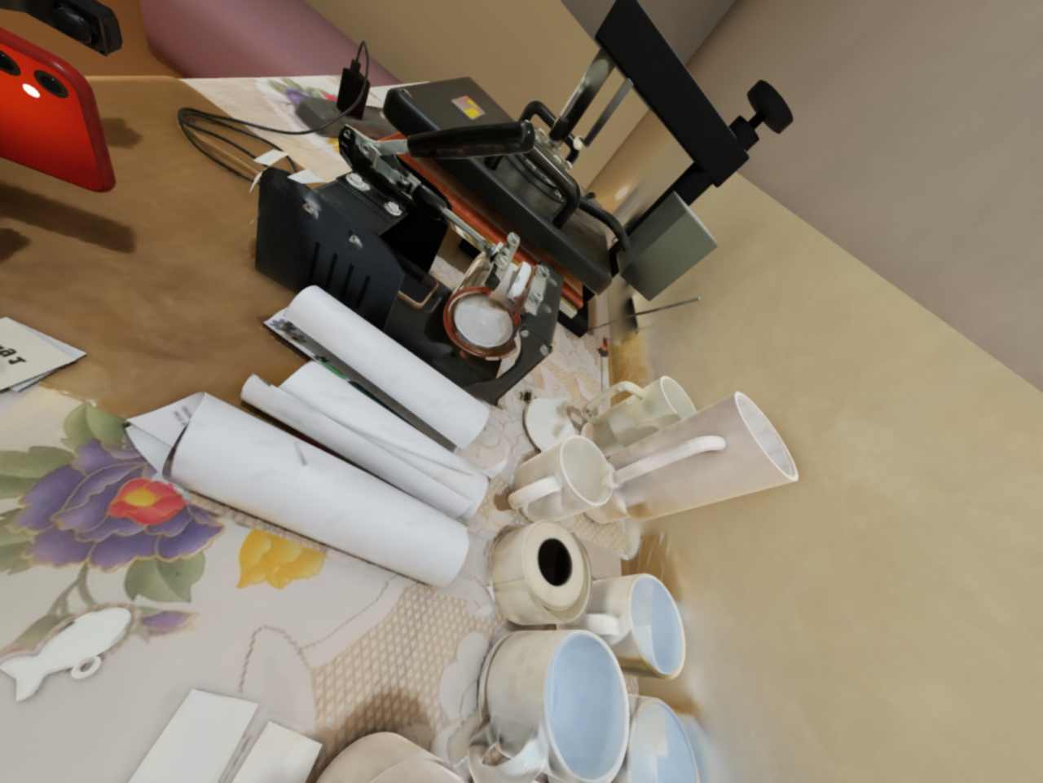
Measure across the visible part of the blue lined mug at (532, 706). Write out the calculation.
True size ≈ 11.8 cm
Edge pixels: (479, 706), (629, 706)
Size in the image = 629 - 479 = 150 px
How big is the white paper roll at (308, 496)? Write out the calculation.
True size ≈ 26.4 cm
Edge pixels: (142, 414), (459, 570)
Size in the image = √((459 - 142)² + (570 - 414)²) = 353 px
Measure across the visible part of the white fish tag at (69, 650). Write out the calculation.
True size ≈ 2.9 cm
Edge pixels: (58, 631), (85, 676)
Size in the image = √((85 - 58)² + (676 - 631)²) = 52 px
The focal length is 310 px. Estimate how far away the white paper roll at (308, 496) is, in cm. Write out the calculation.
Depth = focal length · true size / size in the image = 310 · 26.4 / 353 = 23.2 cm
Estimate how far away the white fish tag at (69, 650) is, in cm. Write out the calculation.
Depth = focal length · true size / size in the image = 310 · 2.9 / 52 = 17.3 cm
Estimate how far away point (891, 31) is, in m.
0.575
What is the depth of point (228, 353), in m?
0.285
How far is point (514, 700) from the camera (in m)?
0.231
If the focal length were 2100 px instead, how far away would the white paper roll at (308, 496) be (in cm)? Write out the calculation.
Depth = focal length · true size / size in the image = 2100 · 26.4 / 353 = 157.1 cm
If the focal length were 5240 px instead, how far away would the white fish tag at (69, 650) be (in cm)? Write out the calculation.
Depth = focal length · true size / size in the image = 5240 · 2.9 / 52 = 292.2 cm
